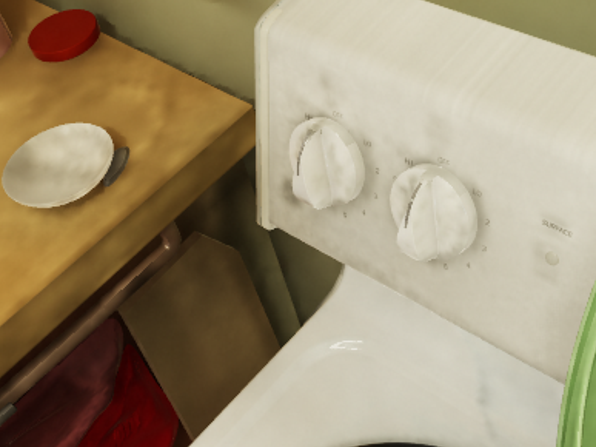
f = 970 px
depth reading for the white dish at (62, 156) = 885 millimetres
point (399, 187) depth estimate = 501 millimetres
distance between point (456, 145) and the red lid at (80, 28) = 630 millimetres
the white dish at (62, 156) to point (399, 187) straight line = 468 millimetres
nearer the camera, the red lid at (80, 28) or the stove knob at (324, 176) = the stove knob
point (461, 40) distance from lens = 488 millimetres
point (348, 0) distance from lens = 533 millimetres
